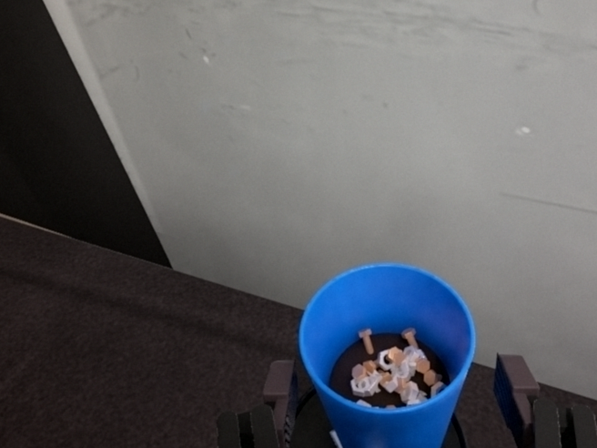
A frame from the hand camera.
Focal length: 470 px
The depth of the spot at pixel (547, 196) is 51.4 centimeters.
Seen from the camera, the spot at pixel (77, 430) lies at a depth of 35.0 centimeters.
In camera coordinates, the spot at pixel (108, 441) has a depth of 34.1 centimeters.
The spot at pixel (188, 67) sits 65.6 centimeters from the camera.
